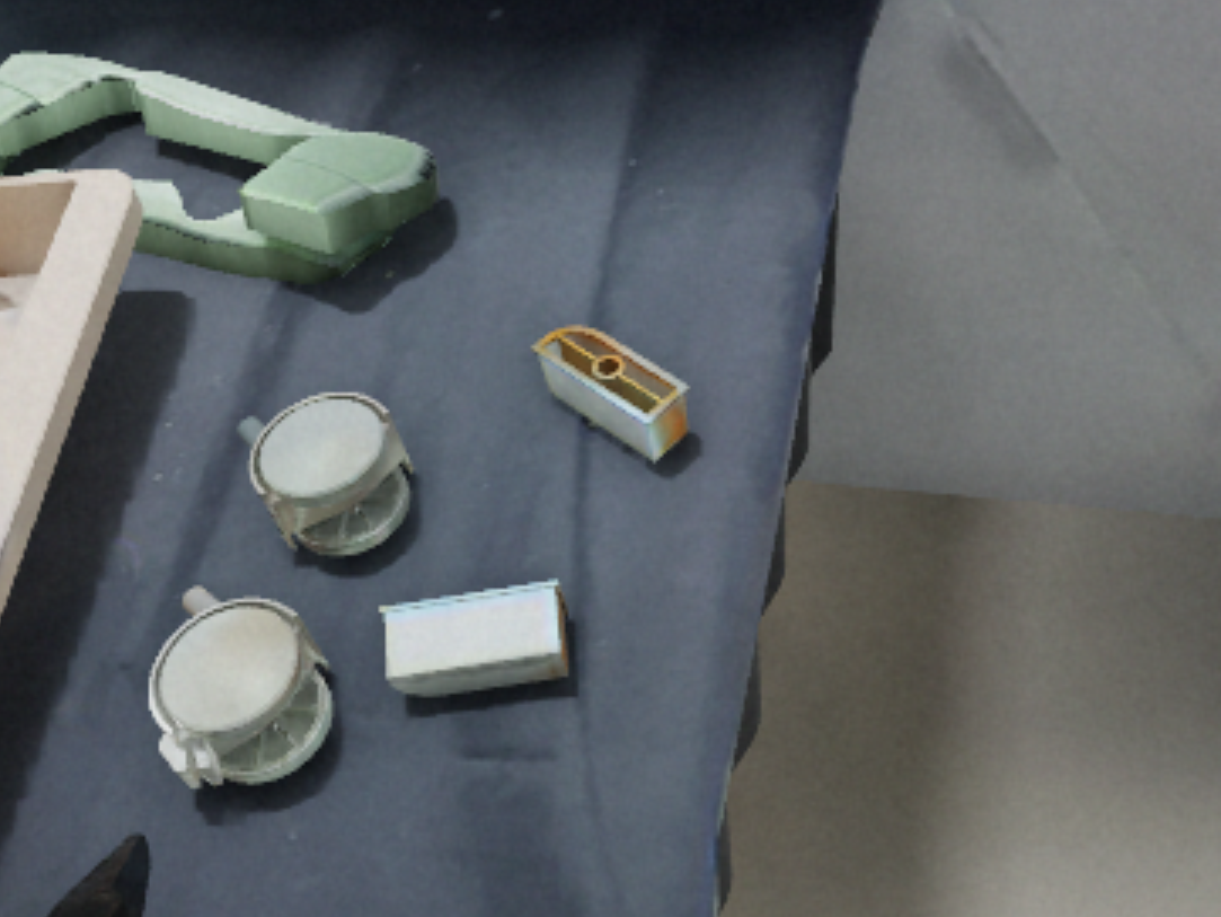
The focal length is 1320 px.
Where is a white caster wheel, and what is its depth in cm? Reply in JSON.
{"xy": [224, 725], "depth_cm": 37.5}
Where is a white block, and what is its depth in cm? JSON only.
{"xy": [485, 624], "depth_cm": 40.3}
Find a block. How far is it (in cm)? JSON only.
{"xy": [590, 377], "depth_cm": 46.8}
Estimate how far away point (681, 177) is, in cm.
54.4
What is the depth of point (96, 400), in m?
0.518
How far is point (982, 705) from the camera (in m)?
0.805
